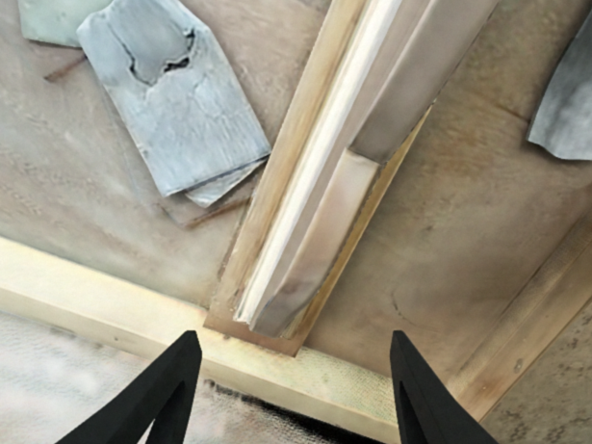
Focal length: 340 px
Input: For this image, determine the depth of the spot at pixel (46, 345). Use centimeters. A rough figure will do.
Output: 21 cm
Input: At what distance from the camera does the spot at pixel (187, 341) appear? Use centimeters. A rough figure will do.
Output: 11 cm
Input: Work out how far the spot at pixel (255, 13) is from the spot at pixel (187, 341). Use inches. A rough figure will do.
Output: 6 in
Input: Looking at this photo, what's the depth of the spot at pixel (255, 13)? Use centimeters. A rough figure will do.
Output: 17 cm
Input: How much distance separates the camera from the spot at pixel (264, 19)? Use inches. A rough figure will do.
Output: 7 in
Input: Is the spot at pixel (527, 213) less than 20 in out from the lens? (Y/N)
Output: Y
